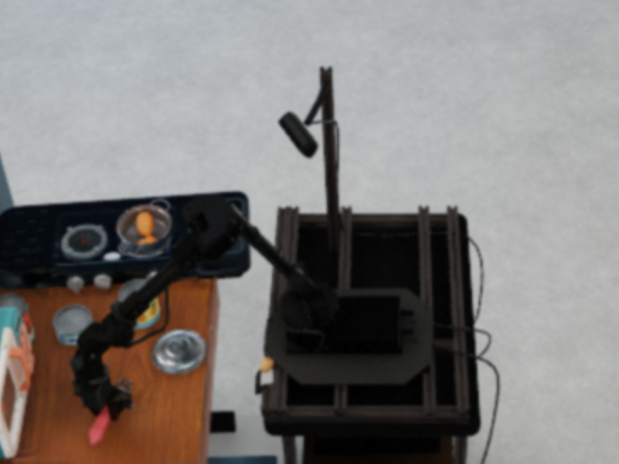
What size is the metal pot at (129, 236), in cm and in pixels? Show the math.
Physical size ≈ 9.9 cm
Opposite edges: (117, 232), (171, 222)
Size in pixels = √((171 − 117)² + (232 − 222)²) = 55 px
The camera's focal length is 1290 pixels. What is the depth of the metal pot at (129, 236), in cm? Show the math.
Distance = focal length × physical size / size in pixels = 1290 × 9.9 / 55 = 232.2 cm
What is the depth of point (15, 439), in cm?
204.9
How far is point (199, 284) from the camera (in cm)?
231.7
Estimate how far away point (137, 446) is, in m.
2.067
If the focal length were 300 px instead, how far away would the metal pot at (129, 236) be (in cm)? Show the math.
Distance = focal length × physical size / size in pixels = 300 × 9.9 / 55 = 54.0 cm
